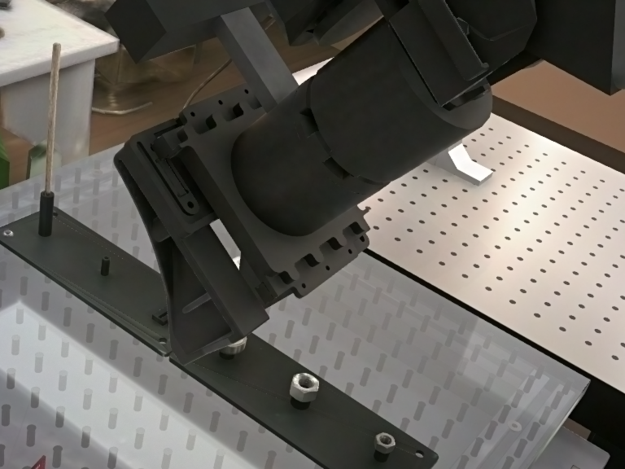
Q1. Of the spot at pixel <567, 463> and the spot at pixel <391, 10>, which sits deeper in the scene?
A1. the spot at pixel <567, 463>

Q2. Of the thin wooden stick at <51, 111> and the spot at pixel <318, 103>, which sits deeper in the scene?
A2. the thin wooden stick at <51, 111>

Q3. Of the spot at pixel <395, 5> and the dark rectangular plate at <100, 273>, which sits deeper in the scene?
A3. the dark rectangular plate at <100, 273>

